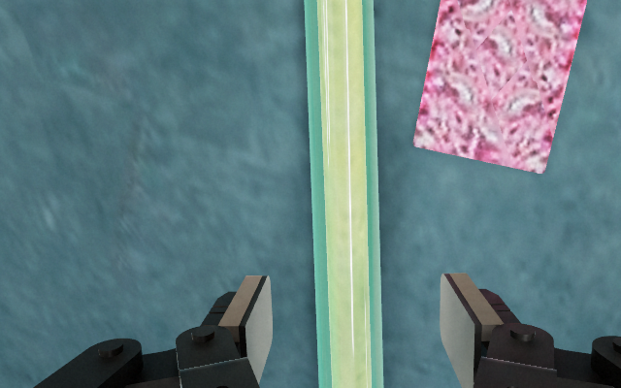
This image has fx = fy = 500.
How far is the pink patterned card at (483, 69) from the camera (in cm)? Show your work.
Real span ≈ 5.7 cm
Edge pixels: (429, 58), (565, 87)
Span in pixels = √((565 - 429)² + (87 - 58)²) = 139 px
Distance = focal length · real span / span in pixels = 500 · 5.7 / 139 = 20.5 cm
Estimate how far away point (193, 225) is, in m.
0.224
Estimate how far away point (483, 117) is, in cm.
20.9
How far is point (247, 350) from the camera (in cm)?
11.9
